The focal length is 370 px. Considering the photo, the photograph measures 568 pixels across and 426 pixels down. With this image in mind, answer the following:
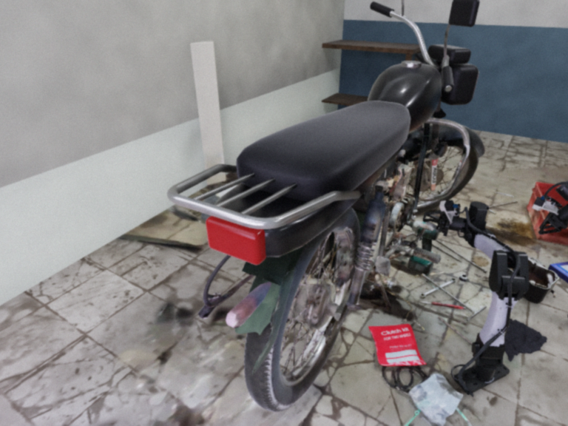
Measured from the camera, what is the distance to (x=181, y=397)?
1.23m

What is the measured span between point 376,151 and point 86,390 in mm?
1207

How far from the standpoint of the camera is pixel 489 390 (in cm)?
122.6

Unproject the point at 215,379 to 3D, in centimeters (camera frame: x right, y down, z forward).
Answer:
(-23.2, 57.2, 128.1)

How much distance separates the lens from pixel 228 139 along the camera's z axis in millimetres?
2692

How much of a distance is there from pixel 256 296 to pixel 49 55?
1.45 meters

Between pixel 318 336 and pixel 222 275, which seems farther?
pixel 222 275

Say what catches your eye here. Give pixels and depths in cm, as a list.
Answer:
- red parts packet [394, 339]: 139.2 cm
- dark grey cloth [515, 334]: 141.1 cm

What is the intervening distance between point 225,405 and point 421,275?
3.398 feet

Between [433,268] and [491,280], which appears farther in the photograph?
[433,268]

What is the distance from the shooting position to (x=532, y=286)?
153.9cm

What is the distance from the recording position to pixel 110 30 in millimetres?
1727

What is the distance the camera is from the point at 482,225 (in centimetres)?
134.2

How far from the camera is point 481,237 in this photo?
1.26 meters

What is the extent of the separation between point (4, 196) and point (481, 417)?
75.10 inches

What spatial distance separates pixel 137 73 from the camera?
6.243 ft

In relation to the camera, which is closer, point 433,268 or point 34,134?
point 34,134

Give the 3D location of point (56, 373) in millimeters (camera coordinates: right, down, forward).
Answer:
(-784, 557, 1313)
